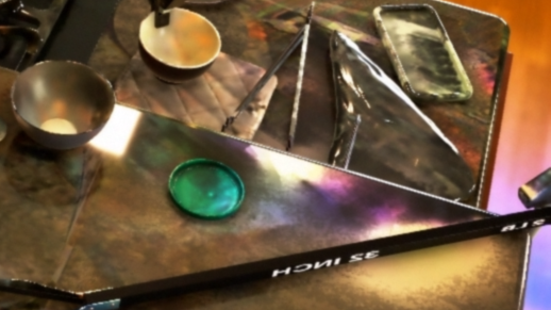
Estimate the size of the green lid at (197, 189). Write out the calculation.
Real size ≈ 9.2 cm
Opposite edges: (168, 189), (243, 189)
Size in the image = 243 - 168 = 75 px
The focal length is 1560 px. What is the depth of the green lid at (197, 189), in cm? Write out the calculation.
Depth = focal length · real size / size in the image = 1560 · 9.2 / 75 = 191.4 cm
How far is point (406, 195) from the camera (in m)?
1.86
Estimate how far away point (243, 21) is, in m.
2.30
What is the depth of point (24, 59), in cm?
214.5
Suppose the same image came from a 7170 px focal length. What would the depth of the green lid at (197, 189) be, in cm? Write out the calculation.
Depth = focal length · real size / size in the image = 7170 · 9.2 / 75 = 879.5 cm
